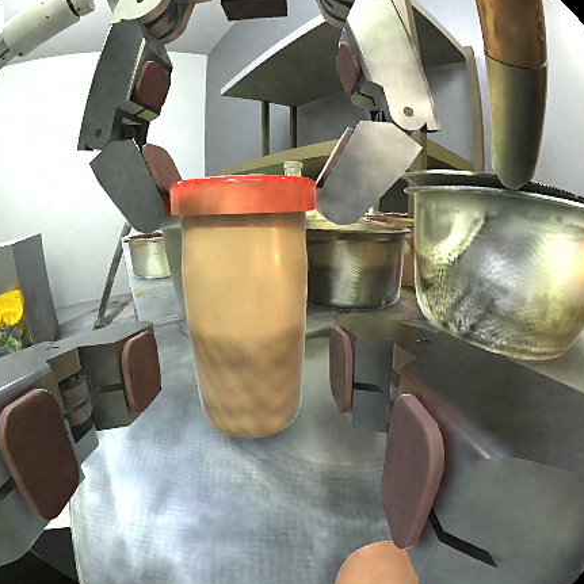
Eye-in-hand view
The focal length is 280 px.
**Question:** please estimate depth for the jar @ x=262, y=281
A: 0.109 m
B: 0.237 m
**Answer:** A

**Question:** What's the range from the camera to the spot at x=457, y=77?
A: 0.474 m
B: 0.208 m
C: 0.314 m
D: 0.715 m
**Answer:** D

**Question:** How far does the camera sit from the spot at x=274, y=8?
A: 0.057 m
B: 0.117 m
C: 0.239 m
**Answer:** B

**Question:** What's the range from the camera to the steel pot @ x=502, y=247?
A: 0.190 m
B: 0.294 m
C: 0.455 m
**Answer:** A

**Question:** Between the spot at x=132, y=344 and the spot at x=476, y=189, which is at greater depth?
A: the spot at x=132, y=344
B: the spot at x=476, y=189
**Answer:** B

